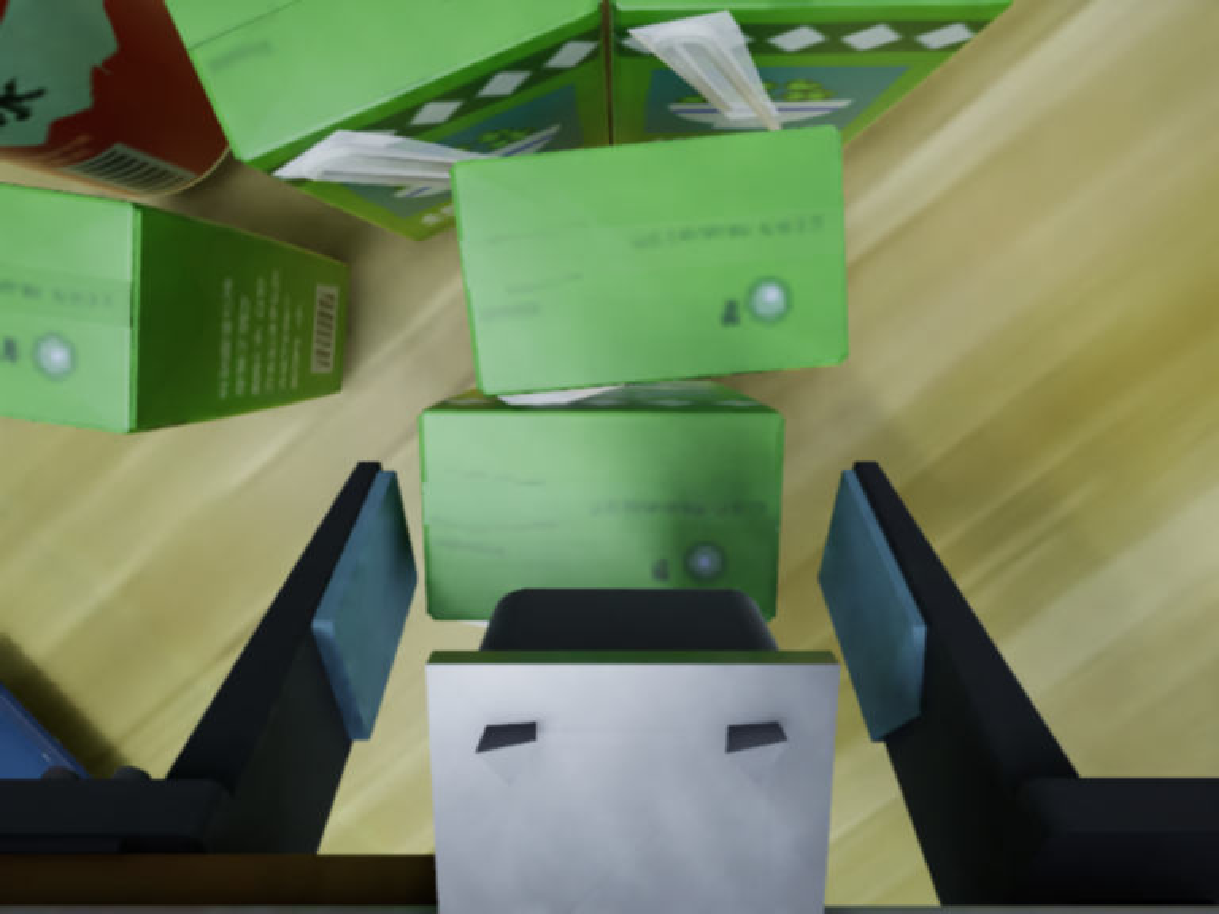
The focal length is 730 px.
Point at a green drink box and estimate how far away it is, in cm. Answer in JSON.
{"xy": [129, 278], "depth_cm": 12.1}
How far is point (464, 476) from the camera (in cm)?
12.6
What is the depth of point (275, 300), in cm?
17.2
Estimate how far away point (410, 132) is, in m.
0.13
